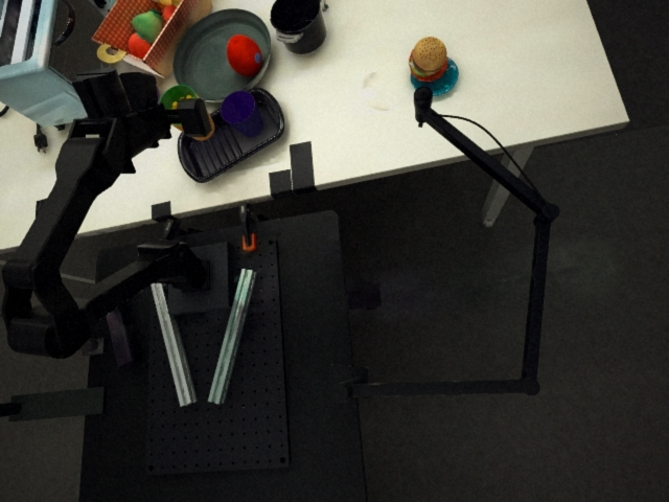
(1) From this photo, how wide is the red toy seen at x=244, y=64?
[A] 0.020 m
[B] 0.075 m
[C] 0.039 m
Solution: [B] 0.075 m
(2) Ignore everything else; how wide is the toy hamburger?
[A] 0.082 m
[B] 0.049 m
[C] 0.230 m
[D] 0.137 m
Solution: [A] 0.082 m
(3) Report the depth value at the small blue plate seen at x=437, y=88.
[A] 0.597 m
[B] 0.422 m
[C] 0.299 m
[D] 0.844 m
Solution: [D] 0.844 m
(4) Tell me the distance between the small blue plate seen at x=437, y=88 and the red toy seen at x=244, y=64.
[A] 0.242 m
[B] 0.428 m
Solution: [B] 0.428 m
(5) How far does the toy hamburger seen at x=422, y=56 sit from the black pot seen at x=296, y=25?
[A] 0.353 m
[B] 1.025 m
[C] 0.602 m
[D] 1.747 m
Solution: [A] 0.353 m
